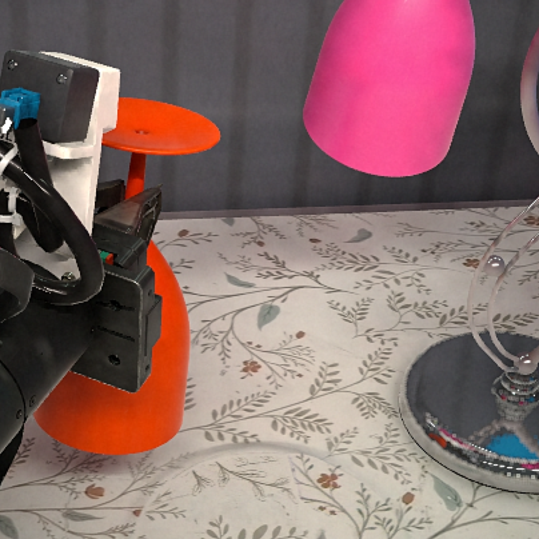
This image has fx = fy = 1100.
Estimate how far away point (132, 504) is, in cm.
62.3
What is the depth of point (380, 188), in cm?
95.3
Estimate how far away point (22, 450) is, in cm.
65.4
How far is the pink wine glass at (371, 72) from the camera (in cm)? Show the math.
True size ≈ 7.7 cm
Endpoints: (319, 57), (464, 100)
Apparent size = √((464 − 319)² + (100 − 57)²) = 151 px
Depth = focal length × true size ÷ apparent size = 1100 × 7.7 ÷ 151 = 56.1 cm
